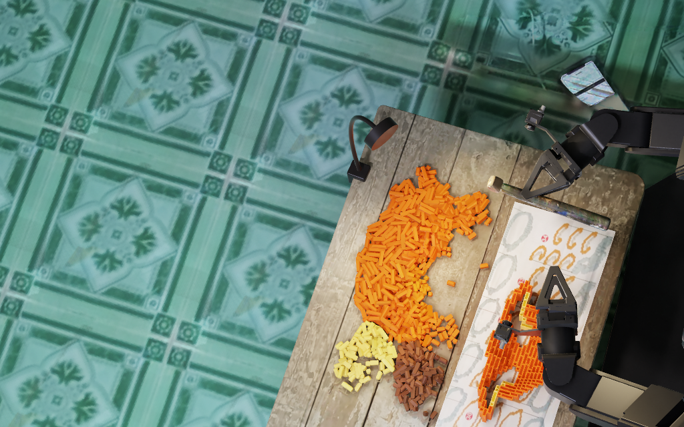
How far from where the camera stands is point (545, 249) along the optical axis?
435.4 centimetres

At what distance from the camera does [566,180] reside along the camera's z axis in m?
4.174

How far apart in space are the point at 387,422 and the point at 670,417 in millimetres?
551

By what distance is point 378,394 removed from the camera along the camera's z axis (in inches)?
168.66

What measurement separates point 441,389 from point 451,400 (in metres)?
0.026

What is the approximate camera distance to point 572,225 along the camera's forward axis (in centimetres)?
436.5

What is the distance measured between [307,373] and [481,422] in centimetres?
31.1

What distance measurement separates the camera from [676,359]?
436.2 centimetres

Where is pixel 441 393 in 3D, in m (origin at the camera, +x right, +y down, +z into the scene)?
(0.170, 0.309, 4.277)

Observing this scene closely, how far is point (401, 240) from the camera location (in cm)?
436.4

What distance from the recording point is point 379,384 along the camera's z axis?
429.0cm

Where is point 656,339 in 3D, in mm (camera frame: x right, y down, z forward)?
(550, 220, 4377)

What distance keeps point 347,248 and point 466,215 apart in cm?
21.7

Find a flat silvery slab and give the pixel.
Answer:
[594, 91]

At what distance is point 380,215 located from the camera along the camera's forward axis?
14.407 feet
